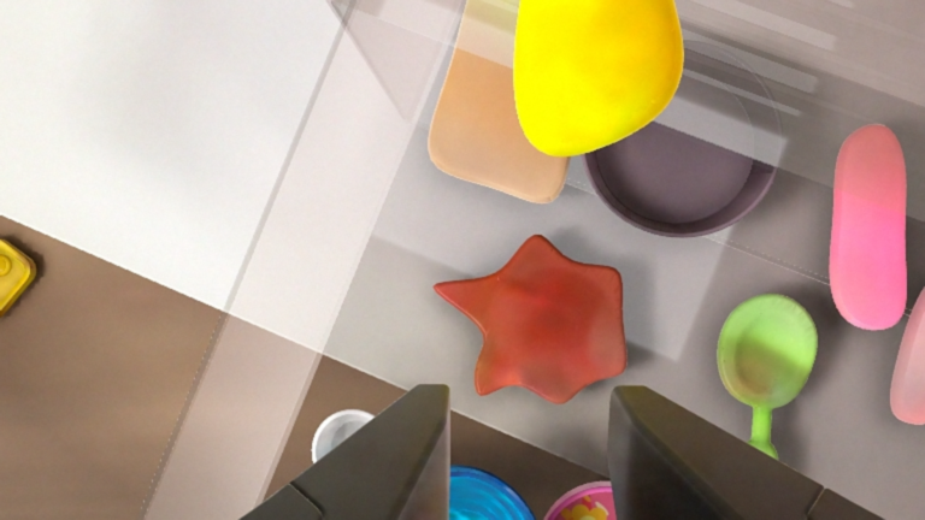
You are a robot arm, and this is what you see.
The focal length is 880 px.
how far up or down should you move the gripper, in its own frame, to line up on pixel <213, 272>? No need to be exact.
Down 5 centimeters
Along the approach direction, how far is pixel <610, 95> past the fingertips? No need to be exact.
Approximately 9 centimeters
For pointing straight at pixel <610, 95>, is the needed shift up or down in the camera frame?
Up
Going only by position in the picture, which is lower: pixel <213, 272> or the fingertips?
The fingertips
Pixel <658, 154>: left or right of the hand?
Right
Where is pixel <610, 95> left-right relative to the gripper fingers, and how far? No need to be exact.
Right 2 centimeters
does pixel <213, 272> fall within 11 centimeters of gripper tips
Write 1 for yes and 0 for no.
0
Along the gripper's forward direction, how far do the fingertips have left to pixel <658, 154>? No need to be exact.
Approximately 21 centimeters
